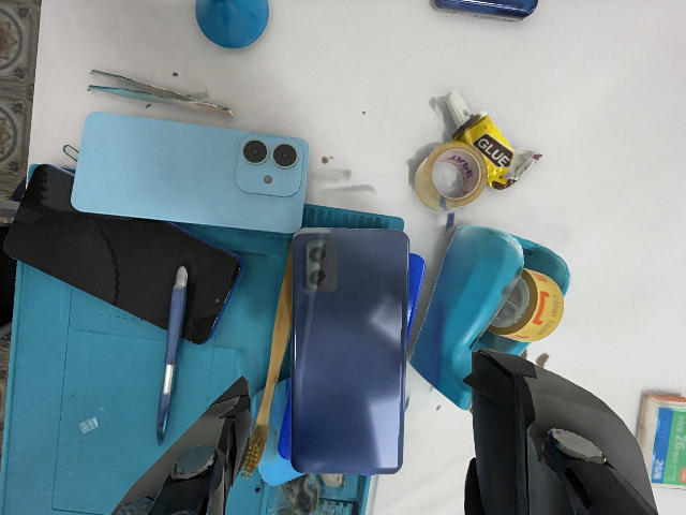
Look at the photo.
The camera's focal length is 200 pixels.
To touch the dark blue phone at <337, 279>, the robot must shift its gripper 10 millimetres to the left, 53 millimetres up and 27 millimetres forward.
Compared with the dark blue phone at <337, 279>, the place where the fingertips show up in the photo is lower.
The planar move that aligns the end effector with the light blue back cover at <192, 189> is 118 millimetres to the left and 118 millimetres up.
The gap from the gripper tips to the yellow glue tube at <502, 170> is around 181 millimetres.
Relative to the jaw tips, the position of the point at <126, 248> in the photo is higher.
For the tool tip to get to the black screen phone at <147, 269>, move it 152 millimetres to the left, 59 millimetres up and 48 millimetres forward.
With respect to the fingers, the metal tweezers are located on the left.
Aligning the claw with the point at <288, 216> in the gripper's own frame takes 48 millimetres to the left and 99 millimetres up.
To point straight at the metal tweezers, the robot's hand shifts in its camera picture up.
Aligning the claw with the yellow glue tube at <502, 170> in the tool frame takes 113 millimetres to the right and 134 millimetres up.
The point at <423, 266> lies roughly 87 millimetres from the fingertips.
